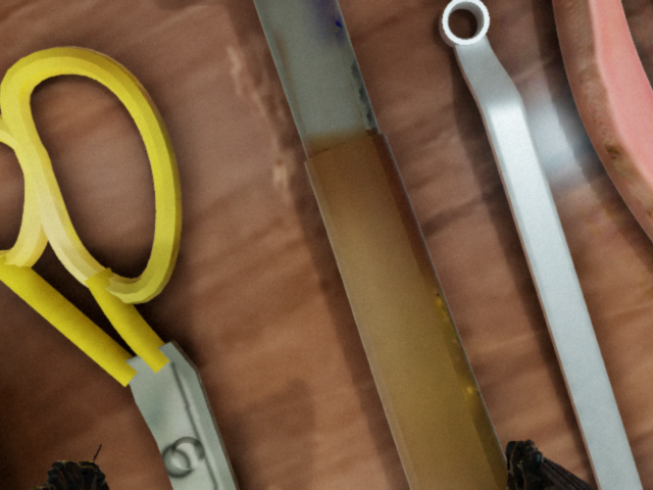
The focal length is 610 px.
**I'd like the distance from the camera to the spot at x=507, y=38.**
approximately 19.5 cm

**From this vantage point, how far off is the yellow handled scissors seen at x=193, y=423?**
approximately 19.3 cm

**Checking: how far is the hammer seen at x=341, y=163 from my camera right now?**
approximately 16.8 cm

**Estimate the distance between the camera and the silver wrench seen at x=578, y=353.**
approximately 18.9 cm

